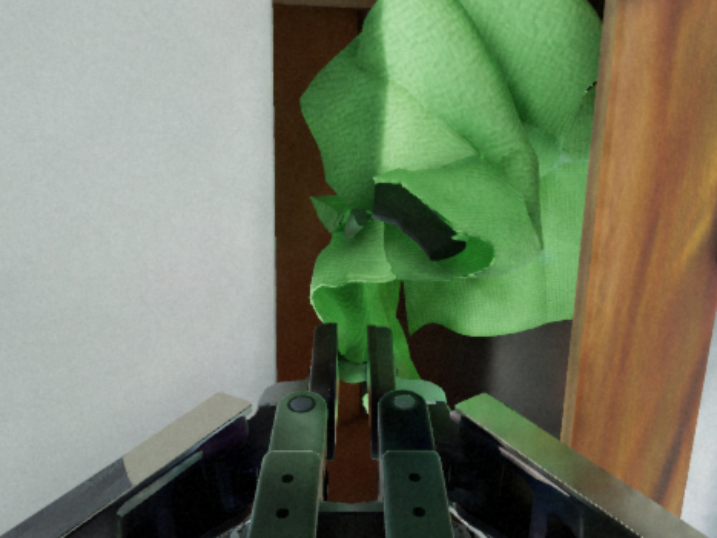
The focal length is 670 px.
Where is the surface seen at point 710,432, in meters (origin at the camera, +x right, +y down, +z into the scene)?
(0.278, 0.129, 0.533)

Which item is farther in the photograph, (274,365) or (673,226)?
(673,226)

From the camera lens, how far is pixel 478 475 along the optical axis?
153mm

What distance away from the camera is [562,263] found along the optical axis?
0.322 m

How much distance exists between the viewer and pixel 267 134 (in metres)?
0.177

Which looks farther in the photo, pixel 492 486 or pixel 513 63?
pixel 513 63

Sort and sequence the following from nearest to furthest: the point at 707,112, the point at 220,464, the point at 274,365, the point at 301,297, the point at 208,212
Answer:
the point at 220,464, the point at 208,212, the point at 274,365, the point at 707,112, the point at 301,297

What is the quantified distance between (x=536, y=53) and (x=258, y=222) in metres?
0.103

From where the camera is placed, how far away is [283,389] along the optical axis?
17.3 cm

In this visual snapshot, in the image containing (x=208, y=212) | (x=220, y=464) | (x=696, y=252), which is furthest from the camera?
(x=696, y=252)

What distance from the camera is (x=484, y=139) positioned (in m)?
0.216

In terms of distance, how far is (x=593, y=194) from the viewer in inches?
7.86

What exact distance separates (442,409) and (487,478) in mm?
20

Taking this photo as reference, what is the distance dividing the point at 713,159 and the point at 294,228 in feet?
0.799

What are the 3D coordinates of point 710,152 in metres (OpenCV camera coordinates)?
(0.133, -0.044, 0.253)

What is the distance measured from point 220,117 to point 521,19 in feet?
0.331

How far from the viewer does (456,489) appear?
0.514 ft

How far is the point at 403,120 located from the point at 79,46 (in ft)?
0.370

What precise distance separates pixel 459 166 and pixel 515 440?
103 millimetres

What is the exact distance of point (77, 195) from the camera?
0.483 ft

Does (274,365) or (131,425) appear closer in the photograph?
(131,425)

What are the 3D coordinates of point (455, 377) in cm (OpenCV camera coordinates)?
(6.2, 6.9, 42.8)

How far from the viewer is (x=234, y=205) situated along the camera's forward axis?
176 mm
